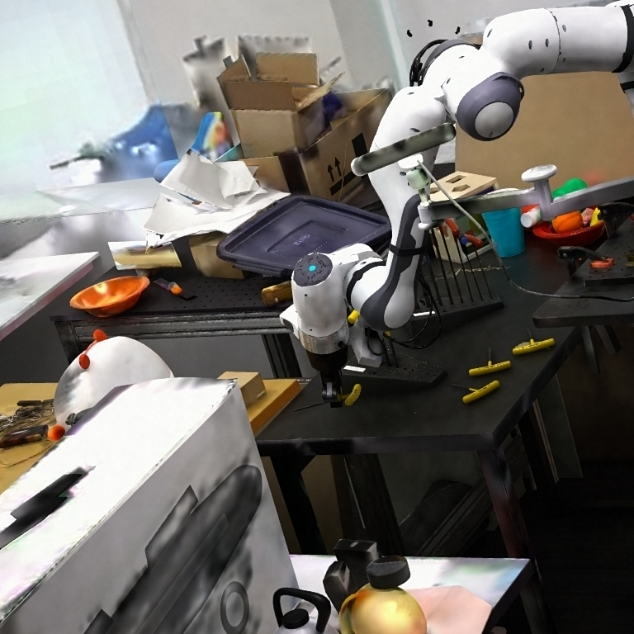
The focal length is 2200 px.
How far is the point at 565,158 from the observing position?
186.98 inches

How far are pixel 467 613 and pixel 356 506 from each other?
201.7 centimetres

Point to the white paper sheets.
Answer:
(231,209)

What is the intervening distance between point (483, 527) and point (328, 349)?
4.375 feet

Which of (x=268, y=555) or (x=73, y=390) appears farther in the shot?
(x=73, y=390)

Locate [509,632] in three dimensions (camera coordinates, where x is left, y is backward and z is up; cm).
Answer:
(-41.1, -470.0, -67.3)

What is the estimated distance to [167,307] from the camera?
4.663 meters

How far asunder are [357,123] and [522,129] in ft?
1.506

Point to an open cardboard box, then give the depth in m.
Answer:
(291, 111), 4.979 m

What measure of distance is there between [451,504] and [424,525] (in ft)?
0.287

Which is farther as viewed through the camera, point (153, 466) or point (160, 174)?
point (160, 174)

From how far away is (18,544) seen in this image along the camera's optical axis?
3160mm

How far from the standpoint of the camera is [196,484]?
11.109 feet

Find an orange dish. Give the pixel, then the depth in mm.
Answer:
[115, 303], 4661 mm

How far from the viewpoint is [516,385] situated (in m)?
4.007

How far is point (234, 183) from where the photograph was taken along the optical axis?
15.912 feet

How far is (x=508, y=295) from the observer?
442.8 centimetres

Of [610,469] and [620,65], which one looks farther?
[610,469]

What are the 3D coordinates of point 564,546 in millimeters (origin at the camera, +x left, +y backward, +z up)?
(-559, -4986, -518)

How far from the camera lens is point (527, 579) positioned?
3561 mm
